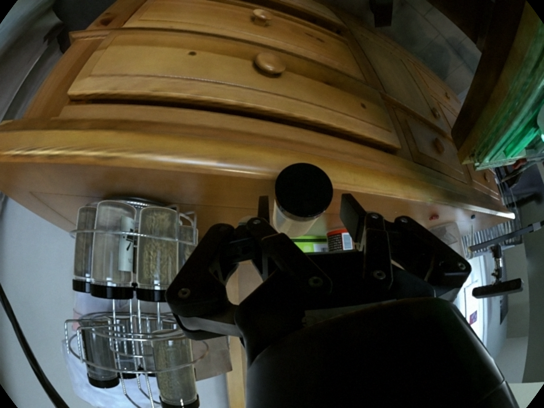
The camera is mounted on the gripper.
### How far from the tips of my gripper is the surface at x=237, y=295?
42.8 cm

### Ignoring left-right and up-down, how far ahead of the fingers along the gripper's pointing direction is the surface at x=365, y=117?
20.0 cm

### What is the remaining forward travel for the fingers to reach the surface at x=264, y=49?
23.3 cm

### Please say if the surface at x=264, y=49 is on the left or right of the tool.
left

### vertical offset, wrist-cam image, gripper line to the surface at x=264, y=49
17.3 cm up

### Which way to the surface at x=365, y=117 from the tool tip, left or right?
right

